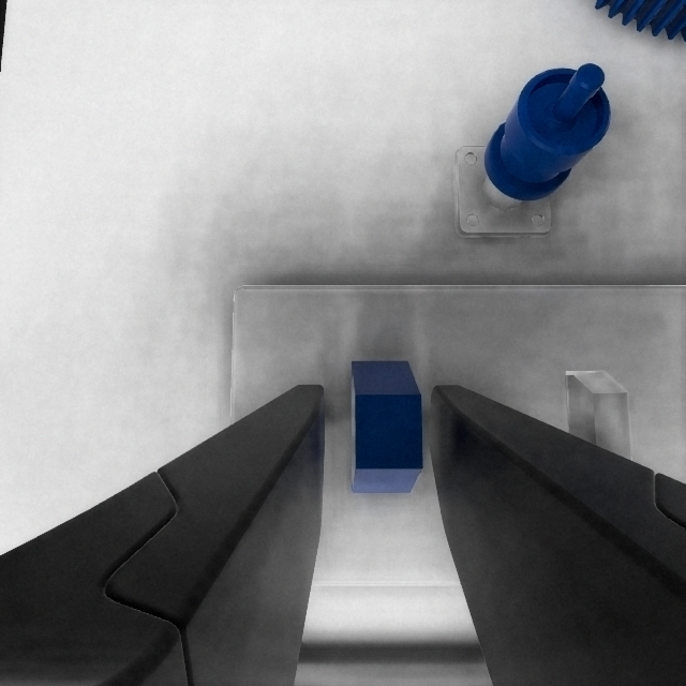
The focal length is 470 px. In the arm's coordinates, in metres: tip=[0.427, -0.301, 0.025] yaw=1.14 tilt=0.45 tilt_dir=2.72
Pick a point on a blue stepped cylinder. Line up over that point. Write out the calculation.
Blue stepped cylinder: pixel (536, 164)
Spot straight below the gripper: (371, 415)
Error right in the image: about 0.024 m
Error up in the image: about 0.037 m
Image right, in the arm's axes = (cos(yaw), sin(yaw)) = (cos(1.14), sin(1.14)) = (0.418, 0.909)
Image up, in the arm's axes = (-sin(yaw), cos(yaw)) = (-0.909, 0.418)
Move = error right * image right + error up * image up = 0.024 * (0.418, 0.909) + 0.037 * (-0.909, 0.418) = (-0.024, 0.037) m
Goal = tip + move = (0.427, -0.301) + (-0.024, 0.037) = (0.403, -0.264) m
Distance to move = sqrt((-0.024)^2 + 0.037^2) = 0.044 m
Lined up before moving (within 0.02 m)? 0.044 >= 0.02, so no
